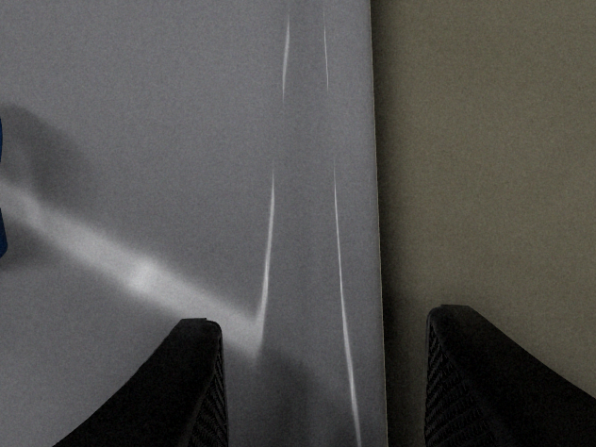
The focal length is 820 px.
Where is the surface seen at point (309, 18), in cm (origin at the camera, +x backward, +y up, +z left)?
(-14.6, 3.7, -0.2)

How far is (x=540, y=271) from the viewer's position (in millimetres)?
138

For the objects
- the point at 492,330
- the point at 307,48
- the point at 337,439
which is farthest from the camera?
the point at 307,48

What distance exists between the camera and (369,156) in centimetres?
13.6

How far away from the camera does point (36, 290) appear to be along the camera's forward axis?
5.91 inches

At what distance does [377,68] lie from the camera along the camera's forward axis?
15.1 centimetres

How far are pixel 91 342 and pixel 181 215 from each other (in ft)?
0.092

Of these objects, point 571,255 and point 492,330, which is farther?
point 571,255

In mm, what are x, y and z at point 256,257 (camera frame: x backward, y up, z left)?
(-144, -6, 7)

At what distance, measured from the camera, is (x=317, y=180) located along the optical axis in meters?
0.138

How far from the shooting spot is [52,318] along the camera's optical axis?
0.148 metres

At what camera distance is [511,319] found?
13.7 cm

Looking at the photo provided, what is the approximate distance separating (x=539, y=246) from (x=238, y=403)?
0.057 meters

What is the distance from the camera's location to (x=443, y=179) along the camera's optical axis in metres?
0.144

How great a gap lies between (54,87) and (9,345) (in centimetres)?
5.1

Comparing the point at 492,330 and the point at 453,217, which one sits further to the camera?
the point at 453,217

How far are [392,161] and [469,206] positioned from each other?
0.051 feet

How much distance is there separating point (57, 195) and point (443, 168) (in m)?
0.072

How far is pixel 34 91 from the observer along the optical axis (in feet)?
0.524

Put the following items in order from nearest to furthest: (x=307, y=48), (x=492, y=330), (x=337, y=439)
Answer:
1. (x=492, y=330)
2. (x=337, y=439)
3. (x=307, y=48)

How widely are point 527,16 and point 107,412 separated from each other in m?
0.104

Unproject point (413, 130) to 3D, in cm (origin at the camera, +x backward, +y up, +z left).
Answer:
(-14.7, 1.7, -2.1)

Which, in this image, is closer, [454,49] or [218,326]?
[218,326]
